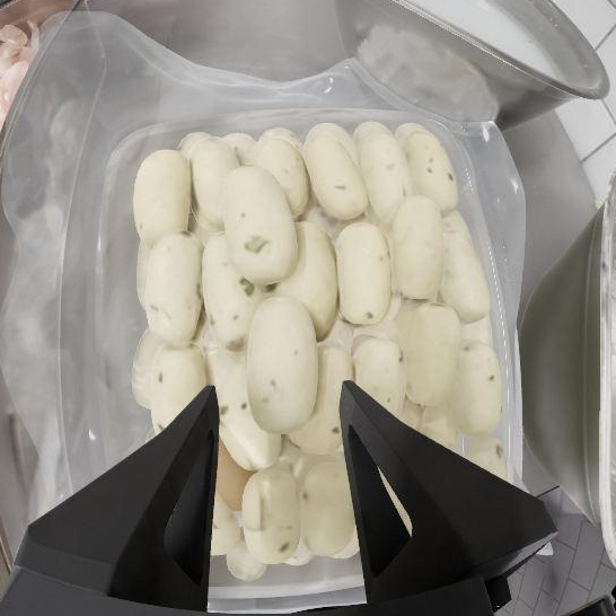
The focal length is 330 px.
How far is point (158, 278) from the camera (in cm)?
15.9
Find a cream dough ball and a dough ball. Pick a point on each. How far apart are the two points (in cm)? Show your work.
Cream dough ball: at (253, 232), depth ~ 13.5 cm
Dough ball: at (282, 326), depth ~ 13.2 cm
Gap across the image ~ 4.0 cm
Depth gap = 13.5 - 13.2 = 0.3 cm
Straight-line distance = sqrt(gap across the image**2 + depth gap**2) = sqrt(4.0**2 + 0.3**2) = 4.0 cm
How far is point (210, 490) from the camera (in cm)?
8.9
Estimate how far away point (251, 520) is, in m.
0.141
